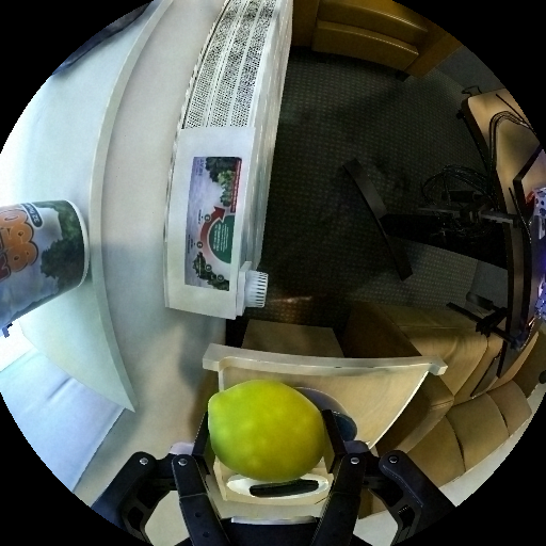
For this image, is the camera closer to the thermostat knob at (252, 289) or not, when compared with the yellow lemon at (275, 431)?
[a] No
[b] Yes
[a]

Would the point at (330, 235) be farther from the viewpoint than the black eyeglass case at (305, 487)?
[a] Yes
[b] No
[a]

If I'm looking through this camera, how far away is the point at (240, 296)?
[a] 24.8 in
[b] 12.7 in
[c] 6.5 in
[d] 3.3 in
[b]

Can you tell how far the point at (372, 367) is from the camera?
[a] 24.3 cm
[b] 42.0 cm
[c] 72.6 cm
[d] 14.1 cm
[a]

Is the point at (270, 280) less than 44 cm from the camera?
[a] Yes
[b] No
[b]

